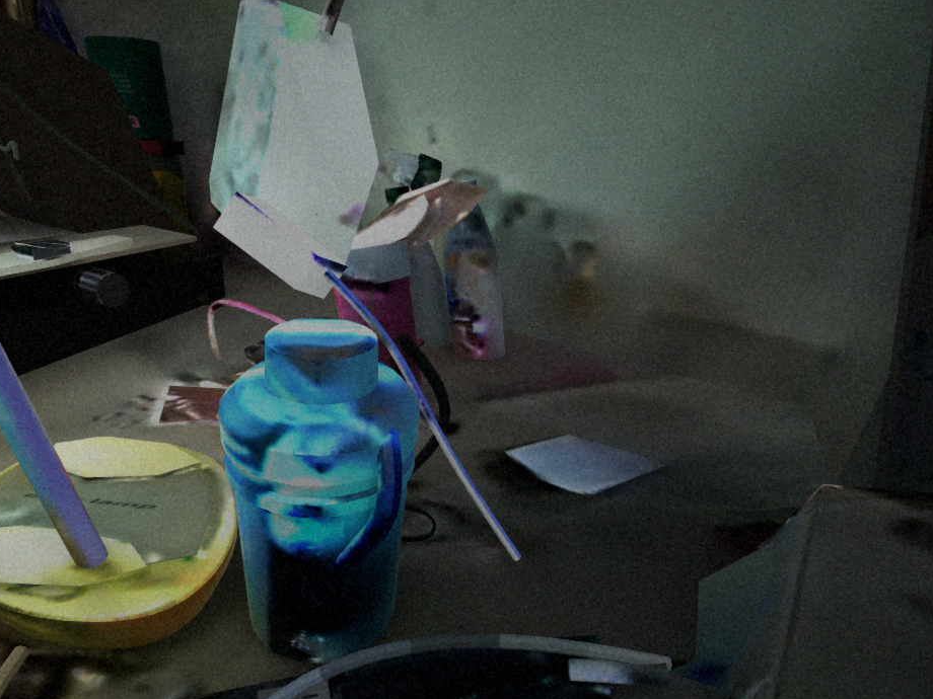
**Question:** how wide is the blue bottle seen at x=339, y=476, more than 0.1m? Answer yes or no.
**Answer:** No.

**Question:** Of the dark reddish-brown sheet seen at x=178, y=408 and the yellow round shell seen at x=64, y=509, which one is farther from the camera?
**Answer:** The dark reddish-brown sheet.

**Question:** checking depth order, the blue bottle seen at x=339, y=476 or the bottle seen at x=477, y=325 nearer the camera?
**Answer:** The blue bottle is nearer the lens.

**Question:** Any idea how far the bottle seen at x=477, y=325 is from the dark reddish-brown sheet seen at x=178, y=408?
**Answer:** It's about 0.306m.

